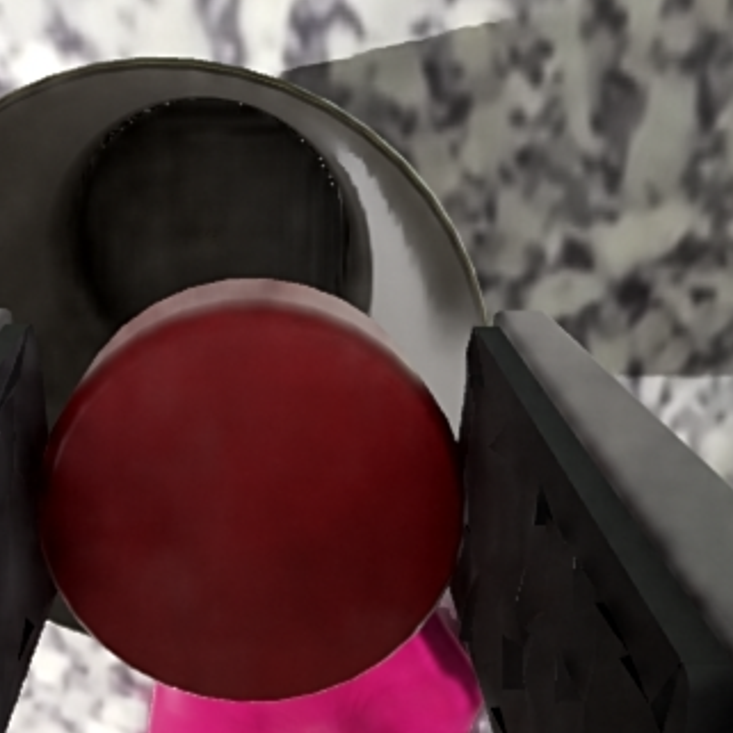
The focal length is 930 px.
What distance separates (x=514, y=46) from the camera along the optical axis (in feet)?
0.663

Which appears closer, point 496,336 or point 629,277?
point 496,336

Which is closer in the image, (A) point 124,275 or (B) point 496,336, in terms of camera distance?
(B) point 496,336

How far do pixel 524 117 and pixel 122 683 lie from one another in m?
0.178

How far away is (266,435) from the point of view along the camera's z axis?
0.068m

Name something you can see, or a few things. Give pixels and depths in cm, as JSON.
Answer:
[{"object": "red bottle cap", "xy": [218, 551], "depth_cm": 7.0}]

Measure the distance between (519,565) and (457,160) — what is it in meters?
0.160

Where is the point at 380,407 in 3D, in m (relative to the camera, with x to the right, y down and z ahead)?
(0.001, 0.003, 0.069)

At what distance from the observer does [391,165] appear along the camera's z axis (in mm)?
116

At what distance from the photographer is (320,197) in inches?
8.09

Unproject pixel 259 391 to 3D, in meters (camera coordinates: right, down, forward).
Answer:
(-0.008, 0.002, 0.067)

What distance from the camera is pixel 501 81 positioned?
204 millimetres

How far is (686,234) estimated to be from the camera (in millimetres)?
220

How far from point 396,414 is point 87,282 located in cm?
15.2

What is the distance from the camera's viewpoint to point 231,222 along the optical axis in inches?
8.08

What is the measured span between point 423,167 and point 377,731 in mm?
149

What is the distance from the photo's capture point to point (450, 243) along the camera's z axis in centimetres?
11.9
